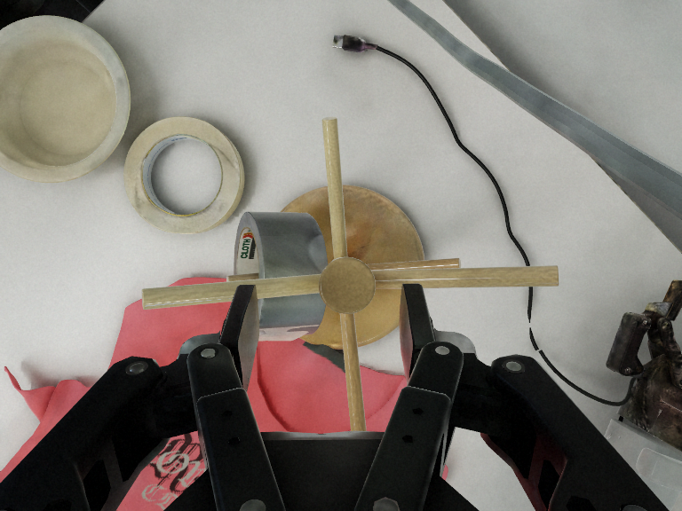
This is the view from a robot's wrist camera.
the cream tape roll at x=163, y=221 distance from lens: 22 inches.
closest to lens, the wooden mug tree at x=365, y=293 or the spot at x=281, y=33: The wooden mug tree at x=365, y=293.
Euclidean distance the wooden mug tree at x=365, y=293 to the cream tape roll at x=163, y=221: 15 inches.
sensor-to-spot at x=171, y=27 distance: 22 inches.
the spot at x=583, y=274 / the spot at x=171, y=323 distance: 17 inches.
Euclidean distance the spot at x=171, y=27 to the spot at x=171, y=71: 2 inches.
